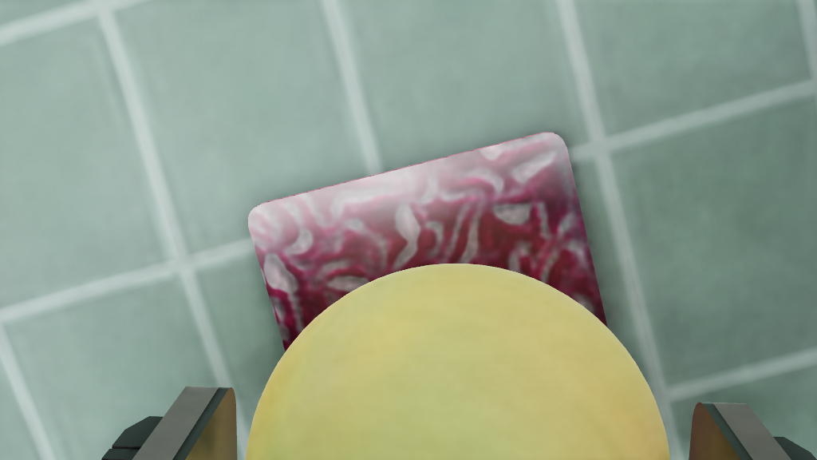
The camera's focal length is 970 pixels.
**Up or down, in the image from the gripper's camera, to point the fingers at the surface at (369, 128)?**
Up.

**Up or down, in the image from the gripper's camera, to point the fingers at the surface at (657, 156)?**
Up.

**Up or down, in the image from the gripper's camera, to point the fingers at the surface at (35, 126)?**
Up.

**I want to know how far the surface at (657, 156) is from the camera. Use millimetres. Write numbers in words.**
One hundred sixty-six millimetres.

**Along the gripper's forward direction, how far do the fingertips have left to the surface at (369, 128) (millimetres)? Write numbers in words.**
Twenty-seven millimetres.

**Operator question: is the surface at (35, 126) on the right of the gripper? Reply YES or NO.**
NO.

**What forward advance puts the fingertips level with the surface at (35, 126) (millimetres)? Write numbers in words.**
Twenty-eight millimetres.

